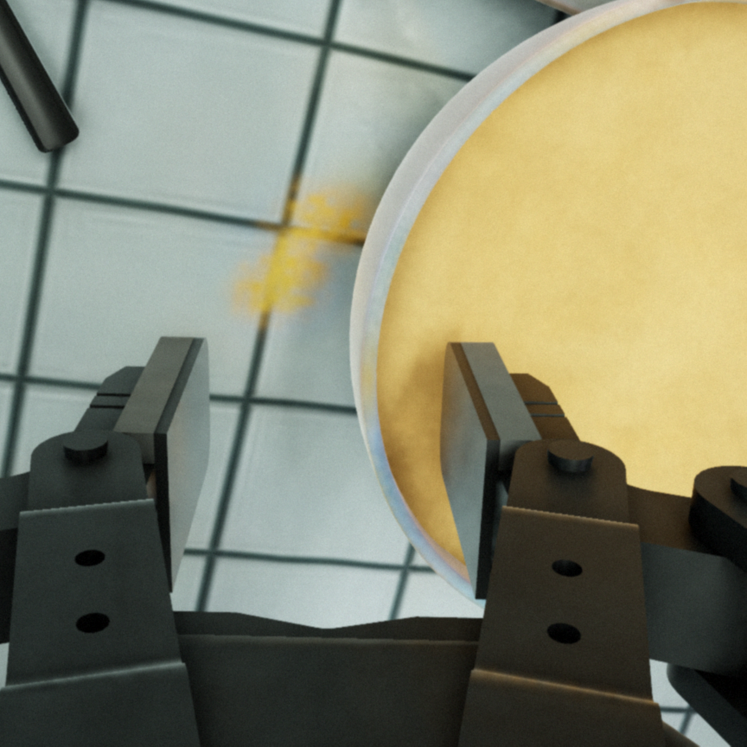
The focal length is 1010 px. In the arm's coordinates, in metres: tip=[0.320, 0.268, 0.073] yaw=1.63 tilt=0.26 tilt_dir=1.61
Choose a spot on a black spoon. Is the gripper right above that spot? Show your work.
Black spoon: at (30, 81)
Where the gripper would land: (249, 289)
Gap right in the image ≈ -0.041 m
Gap up in the image ≈ 0.044 m
Image right, in the arm's axes = (cos(yaw), sin(yaw)) = (cos(1.63), sin(1.63)) = (-0.059, 0.998)
Image up, in the arm's axes = (-sin(yaw), cos(yaw)) = (-0.998, -0.059)
Move = gap right * image right + gap up * image up = -0.041 * (-0.059, 0.998) + 0.044 * (-0.998, -0.059) = (-0.041, -0.044) m
New position = tip + move = (0.320, 0.268) + (-0.041, -0.044) = (0.279, 0.224) m
Distance to move = sqrt((-0.041)^2 + (-0.044)^2) = 0.060 m
Lined up (within 0.02 m)? 0.060 >= 0.02, so no
